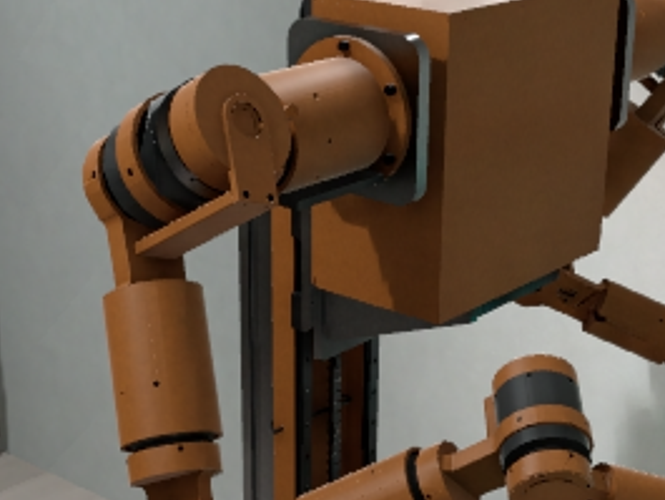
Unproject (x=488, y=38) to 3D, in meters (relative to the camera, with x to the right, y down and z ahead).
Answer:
(0.142, -0.192, 1.356)

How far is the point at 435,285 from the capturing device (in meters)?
1.39

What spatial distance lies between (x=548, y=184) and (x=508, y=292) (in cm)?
11.7

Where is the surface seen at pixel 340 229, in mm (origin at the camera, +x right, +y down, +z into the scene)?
(8, -20, 1451)

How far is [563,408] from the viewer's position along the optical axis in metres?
1.06

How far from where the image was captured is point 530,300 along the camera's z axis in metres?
1.81

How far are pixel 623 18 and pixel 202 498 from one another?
71.7cm

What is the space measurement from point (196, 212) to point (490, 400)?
0.27 metres

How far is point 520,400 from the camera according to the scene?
1.07 m

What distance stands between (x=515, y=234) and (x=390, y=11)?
0.27m

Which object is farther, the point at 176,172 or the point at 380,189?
the point at 380,189

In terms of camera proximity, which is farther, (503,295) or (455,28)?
(503,295)

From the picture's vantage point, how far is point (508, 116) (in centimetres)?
141.0

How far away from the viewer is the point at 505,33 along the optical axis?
1.38 m

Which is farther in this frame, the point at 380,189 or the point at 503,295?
the point at 503,295

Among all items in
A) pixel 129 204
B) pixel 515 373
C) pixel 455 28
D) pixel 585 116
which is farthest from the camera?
pixel 585 116

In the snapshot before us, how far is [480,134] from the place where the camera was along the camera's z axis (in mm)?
1381

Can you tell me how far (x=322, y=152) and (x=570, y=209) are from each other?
388mm

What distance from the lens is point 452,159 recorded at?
1.35m

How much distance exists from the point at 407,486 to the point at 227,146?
0.942 ft

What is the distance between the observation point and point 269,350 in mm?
1720

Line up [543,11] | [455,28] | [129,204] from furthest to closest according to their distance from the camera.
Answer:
[543,11] → [455,28] → [129,204]

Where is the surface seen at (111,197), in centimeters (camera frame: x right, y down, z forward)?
(-17.7, -4.2, 120.4)
